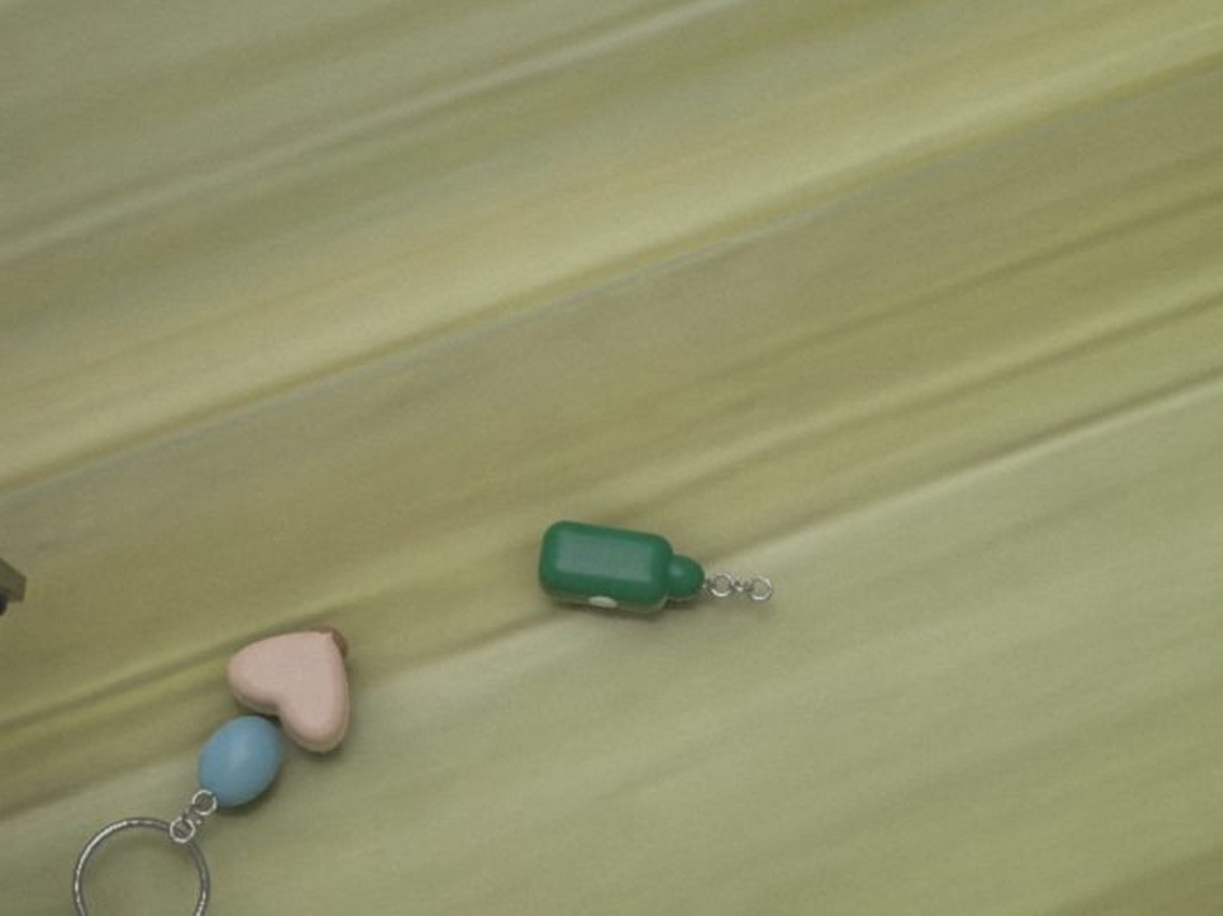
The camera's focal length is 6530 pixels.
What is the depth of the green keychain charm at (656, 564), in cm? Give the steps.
Physical size ≈ 1.3 cm
Opposite edges: (650, 610), (661, 535)
Apparent size = sqrt((661 - 650)^2 + (610 - 535)^2) = 76 px
Depth = focal length * physical size / apparent size = 6530 * 1.3 / 76 = 111.7 cm
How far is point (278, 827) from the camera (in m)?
1.111
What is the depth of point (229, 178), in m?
1.151
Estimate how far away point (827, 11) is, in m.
1.171
